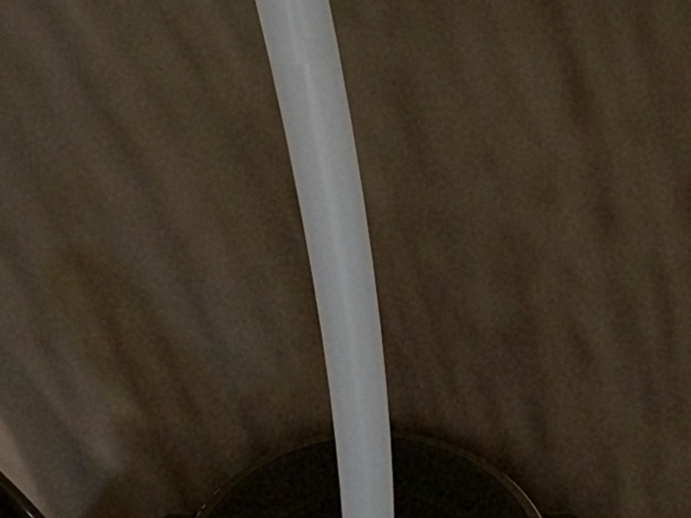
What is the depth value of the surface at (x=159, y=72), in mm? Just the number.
90
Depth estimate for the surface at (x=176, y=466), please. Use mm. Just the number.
118
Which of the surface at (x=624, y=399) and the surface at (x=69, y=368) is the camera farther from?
surface at (x=69, y=368)
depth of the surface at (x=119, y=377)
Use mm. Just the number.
113
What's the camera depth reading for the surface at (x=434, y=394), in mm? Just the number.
100
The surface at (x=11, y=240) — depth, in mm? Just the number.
107
